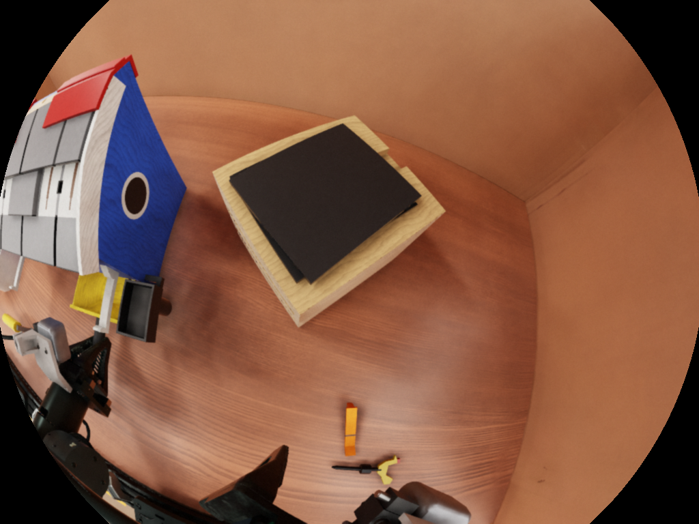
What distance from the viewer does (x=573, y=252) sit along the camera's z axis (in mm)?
340

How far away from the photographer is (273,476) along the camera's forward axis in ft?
0.317

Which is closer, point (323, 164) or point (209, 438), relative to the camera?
point (323, 164)

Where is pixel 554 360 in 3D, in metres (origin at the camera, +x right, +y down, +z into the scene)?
(0.386, 0.185, 0.320)

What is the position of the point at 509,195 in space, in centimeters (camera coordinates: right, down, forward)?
(39.4, -16.4, 49.9)

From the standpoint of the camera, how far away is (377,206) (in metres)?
0.200

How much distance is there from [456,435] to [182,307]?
1.484ft

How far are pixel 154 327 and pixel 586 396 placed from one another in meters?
0.624

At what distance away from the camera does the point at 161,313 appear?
0.802 feet

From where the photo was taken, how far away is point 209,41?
10.89 inches

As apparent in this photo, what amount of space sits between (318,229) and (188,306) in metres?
0.237

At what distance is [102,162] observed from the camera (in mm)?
132

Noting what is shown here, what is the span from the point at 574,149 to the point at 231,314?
0.698 meters

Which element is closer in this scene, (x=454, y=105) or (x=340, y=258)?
(x=340, y=258)

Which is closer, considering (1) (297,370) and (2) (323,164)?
(2) (323,164)

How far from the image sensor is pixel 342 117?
44.4 centimetres

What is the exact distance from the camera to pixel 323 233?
181 mm
